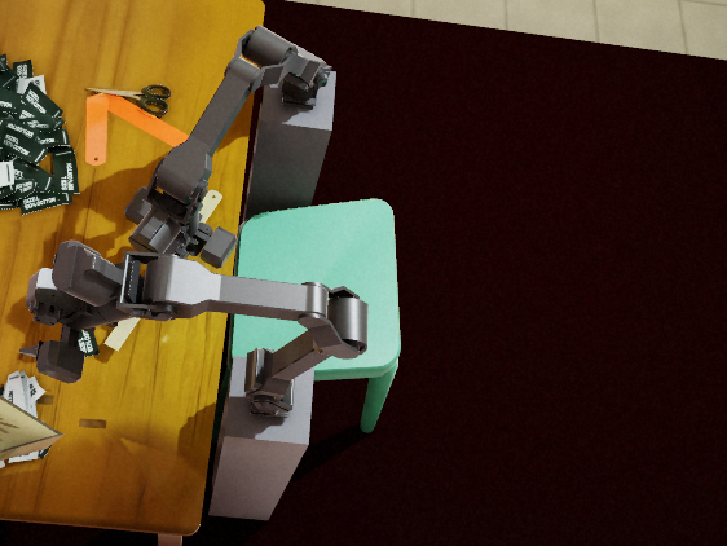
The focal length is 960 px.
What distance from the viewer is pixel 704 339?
2.667 metres

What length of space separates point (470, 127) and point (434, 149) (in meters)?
0.142

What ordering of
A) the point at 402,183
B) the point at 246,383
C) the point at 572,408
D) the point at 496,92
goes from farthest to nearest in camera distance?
the point at 496,92 > the point at 402,183 > the point at 572,408 > the point at 246,383

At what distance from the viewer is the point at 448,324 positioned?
2543 millimetres

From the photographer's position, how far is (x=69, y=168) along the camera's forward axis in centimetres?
171.2

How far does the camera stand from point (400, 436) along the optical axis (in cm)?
239.4

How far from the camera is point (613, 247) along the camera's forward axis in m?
2.735

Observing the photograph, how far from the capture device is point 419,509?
91.71 inches

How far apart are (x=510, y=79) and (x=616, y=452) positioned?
3.772 ft

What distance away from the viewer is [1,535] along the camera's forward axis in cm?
213.0

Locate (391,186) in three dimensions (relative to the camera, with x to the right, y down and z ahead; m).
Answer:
(0.078, -0.242, 2.683)

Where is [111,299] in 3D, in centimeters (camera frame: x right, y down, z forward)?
(-31.0, 3.3, 117.0)

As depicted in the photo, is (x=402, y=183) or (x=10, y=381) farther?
(x=402, y=183)

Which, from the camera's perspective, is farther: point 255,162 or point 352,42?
point 352,42

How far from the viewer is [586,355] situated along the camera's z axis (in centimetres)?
258.1

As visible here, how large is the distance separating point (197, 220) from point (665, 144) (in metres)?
1.841

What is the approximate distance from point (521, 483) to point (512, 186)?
2.779 feet
